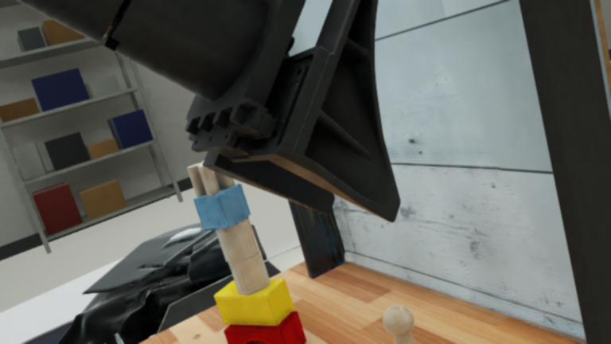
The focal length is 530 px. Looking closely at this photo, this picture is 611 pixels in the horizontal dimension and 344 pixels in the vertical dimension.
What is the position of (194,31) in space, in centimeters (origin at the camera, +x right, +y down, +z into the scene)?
(-4.7, -5.9, 22.2)

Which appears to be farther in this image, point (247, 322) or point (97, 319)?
point (97, 319)

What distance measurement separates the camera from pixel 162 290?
679mm

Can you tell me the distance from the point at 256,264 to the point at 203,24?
0.836 ft

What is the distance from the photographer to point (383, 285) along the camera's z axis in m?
0.518

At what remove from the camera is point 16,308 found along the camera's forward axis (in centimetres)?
96.0

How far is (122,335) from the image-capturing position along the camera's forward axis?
0.646 meters

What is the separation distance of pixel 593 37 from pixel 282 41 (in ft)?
0.530

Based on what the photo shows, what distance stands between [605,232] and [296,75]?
0.187 meters

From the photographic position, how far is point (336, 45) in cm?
22.4

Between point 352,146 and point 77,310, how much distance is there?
0.757m

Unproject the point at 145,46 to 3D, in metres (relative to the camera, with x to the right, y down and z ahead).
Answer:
(-0.067, -0.053, 0.223)

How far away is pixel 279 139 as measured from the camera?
0.217 m

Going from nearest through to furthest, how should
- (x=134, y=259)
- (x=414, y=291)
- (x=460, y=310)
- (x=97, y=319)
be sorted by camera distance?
1. (x=460, y=310)
2. (x=414, y=291)
3. (x=97, y=319)
4. (x=134, y=259)

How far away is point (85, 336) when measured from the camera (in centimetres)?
65.5

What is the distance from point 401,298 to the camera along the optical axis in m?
0.483

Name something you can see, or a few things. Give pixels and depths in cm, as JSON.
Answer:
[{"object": "yellow block", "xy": [268, 312], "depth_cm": 43.2}, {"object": "blue block", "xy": [224, 213], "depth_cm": 41.9}, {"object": "plain wooden cylinder", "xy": [258, 280], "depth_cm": 43.6}, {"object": "plain wooden toy", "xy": [402, 324], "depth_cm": 33.7}]

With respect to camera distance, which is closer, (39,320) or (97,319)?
(97,319)
